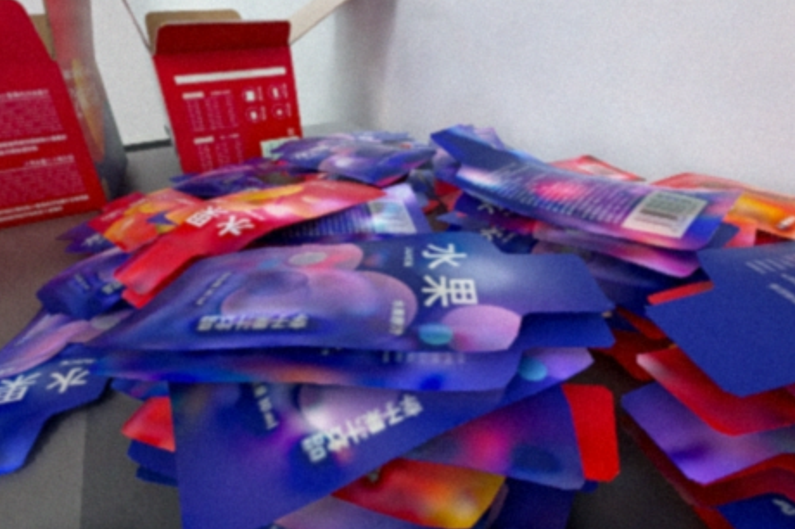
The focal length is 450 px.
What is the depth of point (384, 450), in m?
0.103
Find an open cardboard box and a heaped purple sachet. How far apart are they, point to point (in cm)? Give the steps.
Open cardboard box: pixel (222, 95), depth ≈ 50.4 cm
Heaped purple sachet: pixel (692, 211), depth ≈ 17.6 cm
Gap across the image ≈ 35.8 cm
Depth gap = 50.4 - 17.6 = 32.8 cm
Total distance = √(gap across the image² + depth gap²) = √(35.8² + 32.8²) = 48.6 cm
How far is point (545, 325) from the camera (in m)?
0.126
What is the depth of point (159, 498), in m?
0.154
